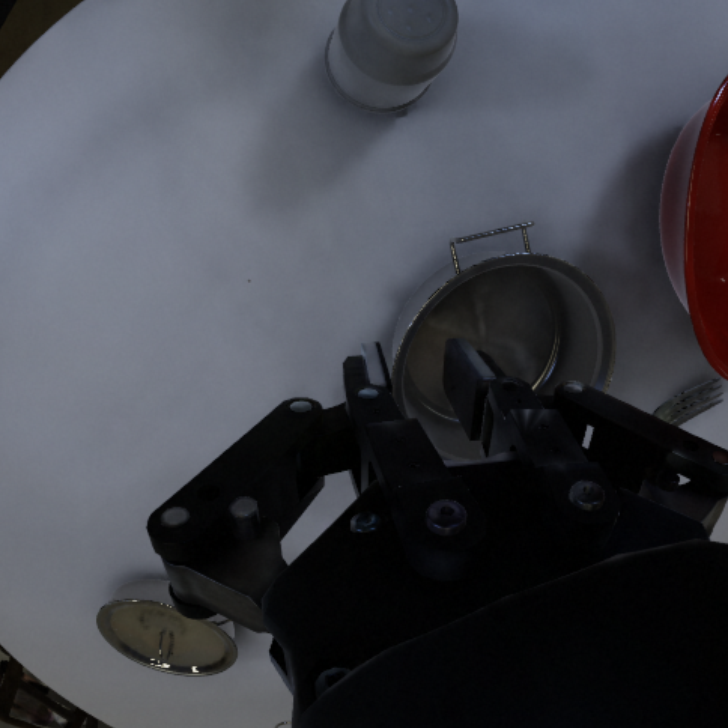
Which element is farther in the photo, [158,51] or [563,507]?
[158,51]

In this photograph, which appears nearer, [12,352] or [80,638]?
[12,352]

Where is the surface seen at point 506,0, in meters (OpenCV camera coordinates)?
(0.068, -0.157, 0.156)

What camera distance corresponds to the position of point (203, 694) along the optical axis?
344mm

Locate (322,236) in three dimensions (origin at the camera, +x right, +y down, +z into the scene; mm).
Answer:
(-17, -54, 193)

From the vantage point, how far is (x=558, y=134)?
7.23 inches

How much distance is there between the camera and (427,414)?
9.03 inches

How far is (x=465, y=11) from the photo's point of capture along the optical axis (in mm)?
158

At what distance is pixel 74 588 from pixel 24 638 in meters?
0.145

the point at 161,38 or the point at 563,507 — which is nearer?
the point at 563,507

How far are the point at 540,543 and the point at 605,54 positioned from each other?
0.710ft

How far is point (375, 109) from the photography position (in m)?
0.165

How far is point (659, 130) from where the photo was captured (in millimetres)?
185

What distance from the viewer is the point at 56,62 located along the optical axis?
145mm

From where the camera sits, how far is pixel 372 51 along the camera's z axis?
0.365ft

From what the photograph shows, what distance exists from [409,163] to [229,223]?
81 mm

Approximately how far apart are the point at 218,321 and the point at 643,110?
0.233 meters
